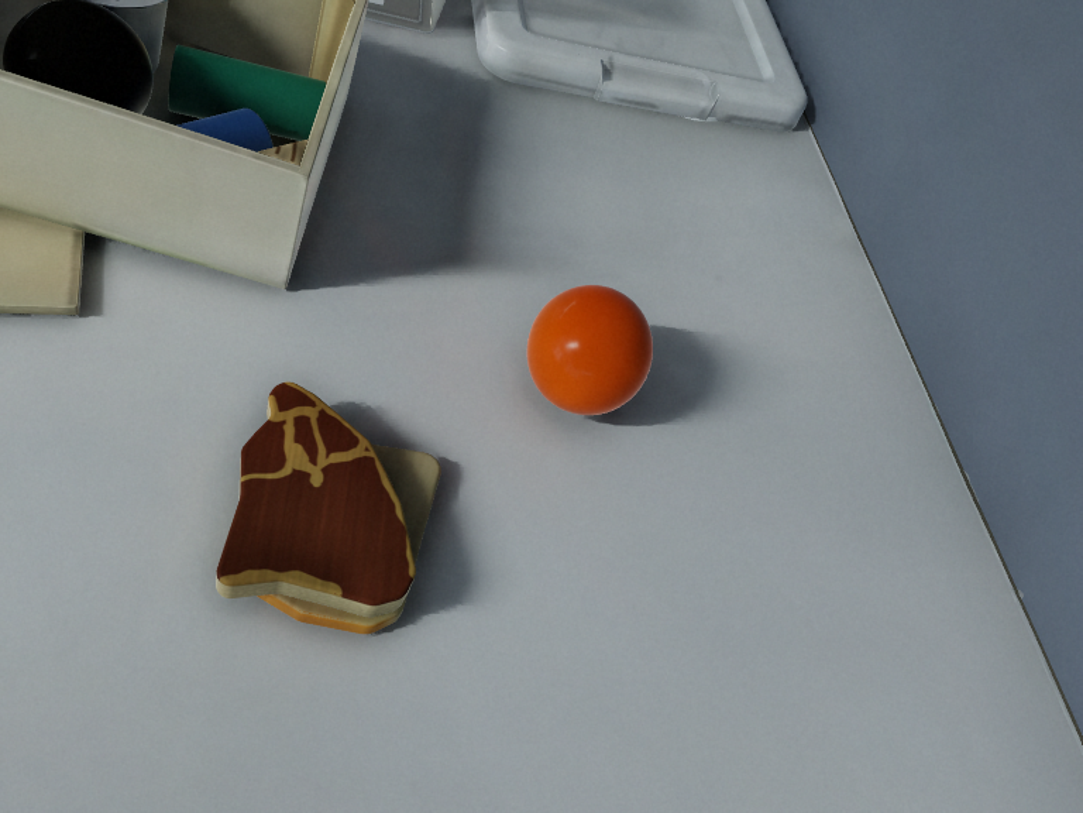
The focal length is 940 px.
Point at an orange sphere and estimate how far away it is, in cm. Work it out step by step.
Pixel: (581, 374)
Endpoints: (590, 285), (590, 414)
Apparent size = 414 - 285 = 129 px
Actual size ≈ 5.1 cm
Distance = focal length × actual size / apparent size = 940 × 5.1 / 129 = 37.2 cm
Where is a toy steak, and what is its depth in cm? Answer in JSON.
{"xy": [357, 562], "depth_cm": 30.2}
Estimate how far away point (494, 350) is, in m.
0.396
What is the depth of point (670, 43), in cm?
55.3
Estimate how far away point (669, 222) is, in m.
0.478
